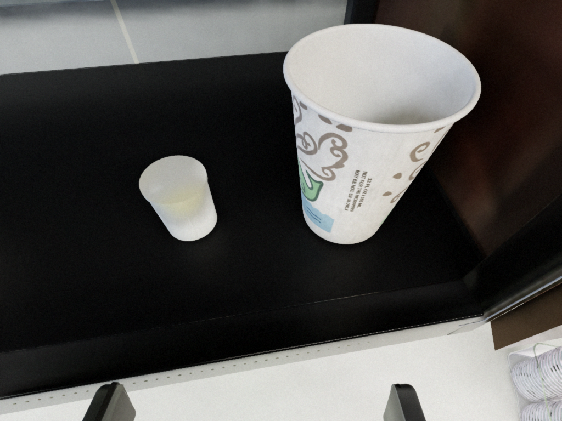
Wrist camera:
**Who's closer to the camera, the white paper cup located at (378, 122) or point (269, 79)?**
white paper cup located at (378, 122)

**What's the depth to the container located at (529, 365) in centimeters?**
69.6

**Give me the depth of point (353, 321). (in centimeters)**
19.0

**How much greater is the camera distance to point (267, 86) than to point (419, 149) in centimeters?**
19.7

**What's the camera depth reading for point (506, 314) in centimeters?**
22.3

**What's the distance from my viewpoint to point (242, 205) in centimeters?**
24.5

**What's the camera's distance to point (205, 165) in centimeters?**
26.9

